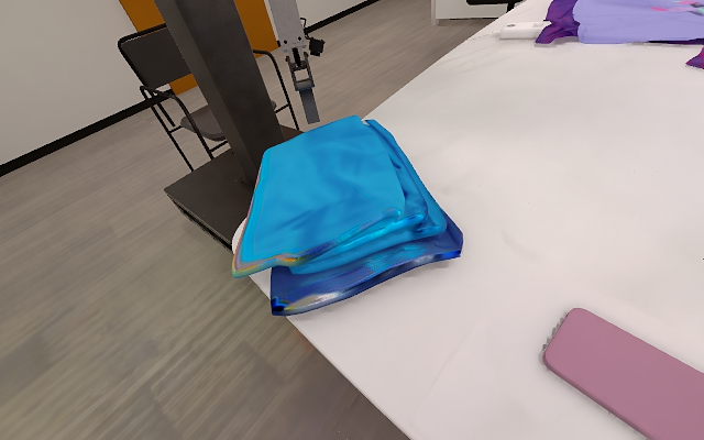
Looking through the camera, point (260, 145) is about thirty-six inches away.
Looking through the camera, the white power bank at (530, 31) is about thirty-three inches away.
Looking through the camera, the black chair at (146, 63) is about fifty-six inches away.
